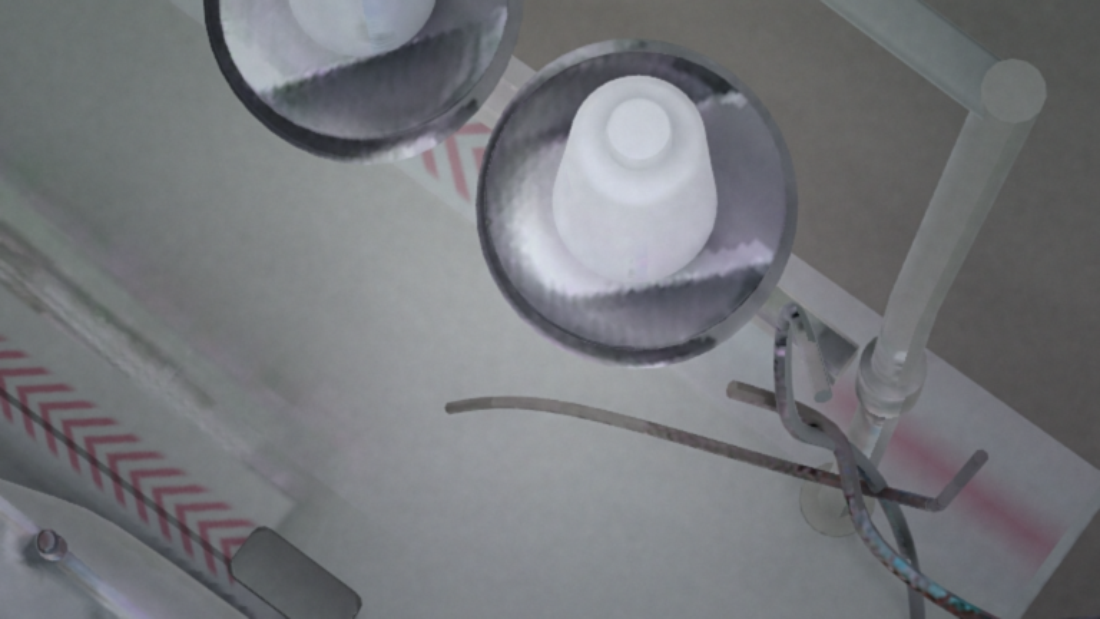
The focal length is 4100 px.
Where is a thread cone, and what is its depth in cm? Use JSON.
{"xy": [610, 166], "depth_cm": 132.7}
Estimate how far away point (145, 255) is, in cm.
173.8
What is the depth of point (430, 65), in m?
1.441
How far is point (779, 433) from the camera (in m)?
1.724
